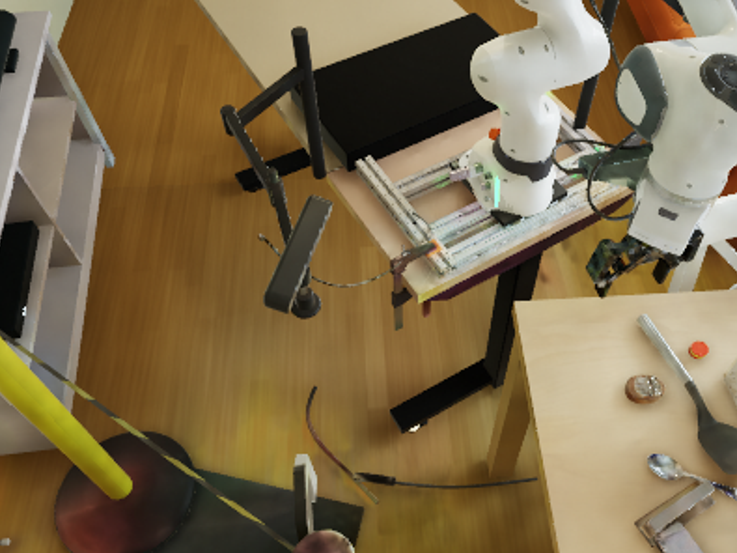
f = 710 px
Subtracting the depth of the spot at (631, 516) from that of the spot at (392, 83) gives 0.58 meters.
Subtracting the depth of the barrier post at (124, 499) from that of the spot at (256, 241) gives 0.57 meters.
Subtracting the depth of the spot at (676, 228) from that of the spot at (4, 81) gives 1.31 meters.
The spot at (527, 475) appears at a camera distance of 1.90 meters.
From where the picture was taken, the spot at (336, 505) is about 1.89 meters away.
Going straight from the spot at (676, 228) to the barrier post at (124, 499) covers 1.61 meters.
Measured point to point, the spot at (392, 83) and the spot at (631, 516) are 1.09 meters apart.
